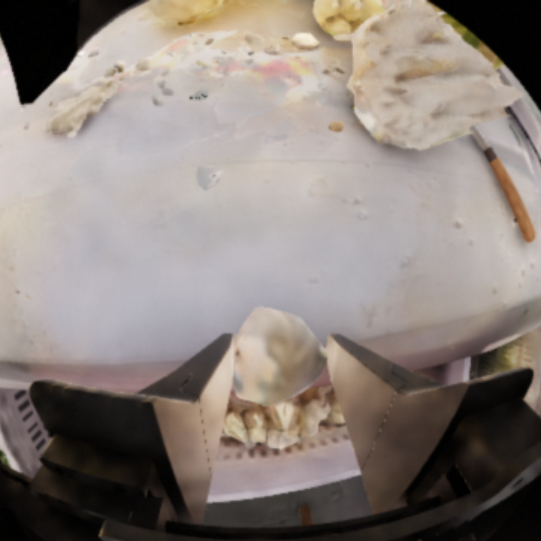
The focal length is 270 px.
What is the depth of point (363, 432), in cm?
7.3
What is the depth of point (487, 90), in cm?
8.9
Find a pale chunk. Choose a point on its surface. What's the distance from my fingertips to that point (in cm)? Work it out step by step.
Where the fingertips would meet: at (278, 345), depth ≈ 11.2 cm
Pale chunk: at (268, 362), depth ≈ 10.4 cm
Ahead = object depth − fingertip depth = 10.4 − 11.2 = -0.8 cm
Right of the fingertips ≈ -0.4 cm
Down from the fingertips ≈ 0.5 cm
Straight-line distance = √(ahead² + right² + down²) = √((-0.8)² + (-0.4)² + 0.5²) = 1.0 cm
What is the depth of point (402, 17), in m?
0.092
